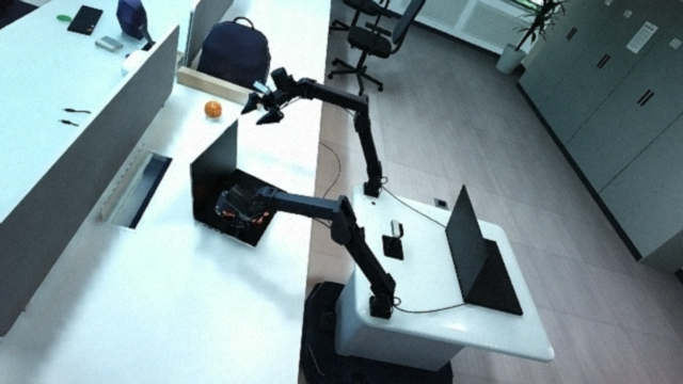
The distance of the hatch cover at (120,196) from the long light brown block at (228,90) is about 0.79m.
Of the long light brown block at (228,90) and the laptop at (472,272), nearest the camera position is the laptop.
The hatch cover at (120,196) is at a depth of 1.34m.
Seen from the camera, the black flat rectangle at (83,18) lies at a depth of 2.01m.
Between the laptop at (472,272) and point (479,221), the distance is 0.56m.
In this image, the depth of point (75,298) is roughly 1.06m.
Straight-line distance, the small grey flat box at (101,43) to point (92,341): 1.46m.
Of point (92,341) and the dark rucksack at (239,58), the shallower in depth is point (92,341).
